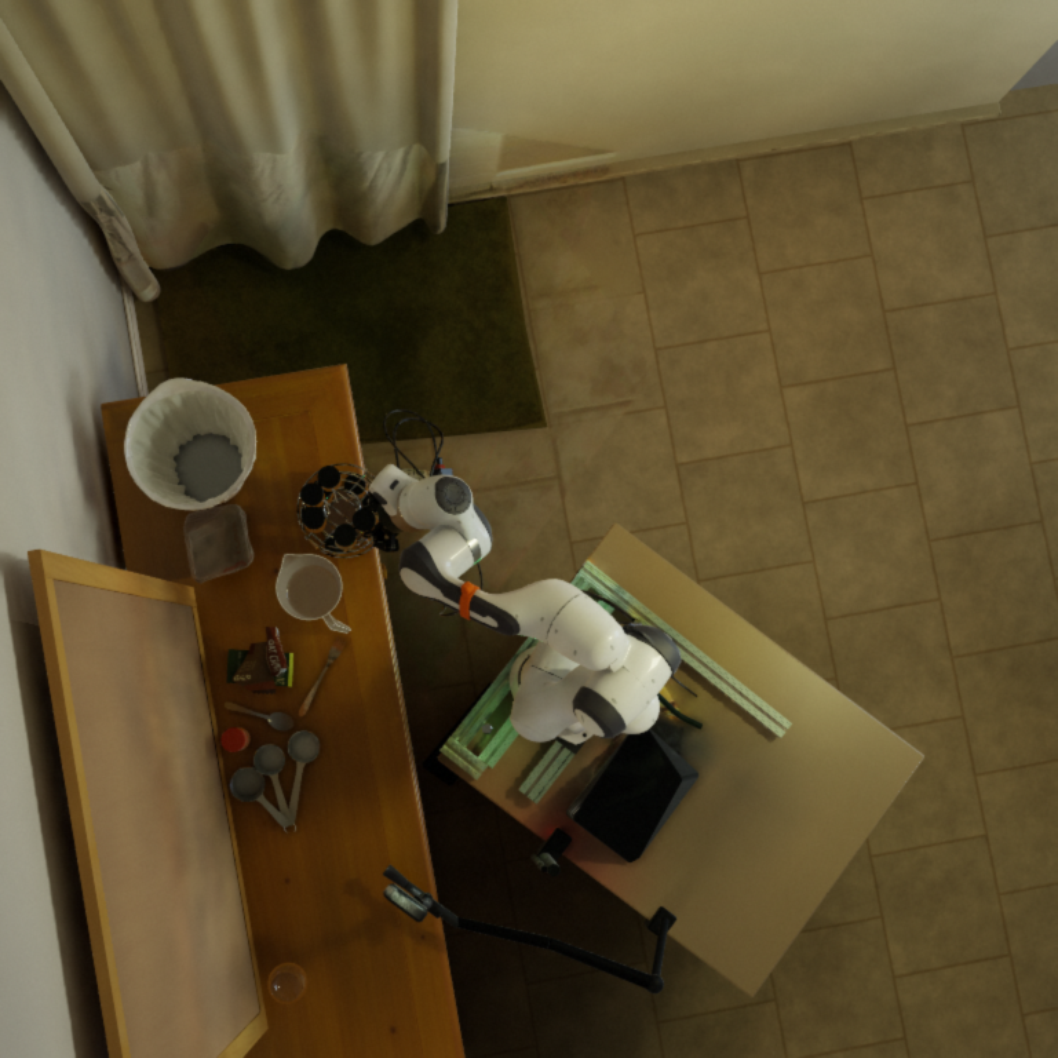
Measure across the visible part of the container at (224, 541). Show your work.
True span ≈ 12.3 cm
Edges: (187, 549), (247, 537)
Apparent span = √((247 − 187)² + (549 − 537)²) = 61 px
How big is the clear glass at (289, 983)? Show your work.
True span ≈ 7.9 cm
Edges: (267, 983), (307, 983)
Apparent span = 307 − 267 = 40 px
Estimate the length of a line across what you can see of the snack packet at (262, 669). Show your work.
True span ≈ 12.2 cm
Edges: (250, 691), (279, 638)
Apparent span = √((279 − 250)² + (691 − 638)²) = 60 px
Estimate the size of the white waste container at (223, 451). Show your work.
True span ≈ 24.6 cm
Edges: (155, 502), (223, 390)
Apparent span = √((223 − 155)² + (502 − 390)²) = 131 px
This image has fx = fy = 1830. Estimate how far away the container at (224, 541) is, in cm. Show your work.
Depth = focal length × true span / apparent span = 1830 × 12.3 / 61 = 369.0 cm
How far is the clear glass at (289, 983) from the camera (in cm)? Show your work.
Depth = focal length × true span / apparent span = 1830 × 7.9 / 40 = 361.4 cm
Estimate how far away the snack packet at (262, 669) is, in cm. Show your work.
Depth = focal length × true span / apparent span = 1830 × 12.2 / 60 = 372.1 cm
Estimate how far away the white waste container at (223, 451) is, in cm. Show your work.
Depth = focal length × true span / apparent span = 1830 × 24.6 / 131 = 343.6 cm
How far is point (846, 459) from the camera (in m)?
4.732
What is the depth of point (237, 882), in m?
3.641
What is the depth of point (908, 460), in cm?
474.1
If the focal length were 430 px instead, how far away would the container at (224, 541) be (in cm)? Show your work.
Depth = focal length × true span / apparent span = 430 × 12.3 / 61 = 86.7 cm
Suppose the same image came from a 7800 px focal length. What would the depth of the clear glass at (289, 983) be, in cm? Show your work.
Depth = focal length × true span / apparent span = 7800 × 7.9 / 40 = 1540.5 cm
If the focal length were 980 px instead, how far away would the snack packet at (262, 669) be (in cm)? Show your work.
Depth = focal length × true span / apparent span = 980 × 12.2 / 60 = 199.3 cm
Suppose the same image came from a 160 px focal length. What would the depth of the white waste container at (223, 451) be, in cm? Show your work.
Depth = focal length × true span / apparent span = 160 × 24.6 / 131 = 30.0 cm
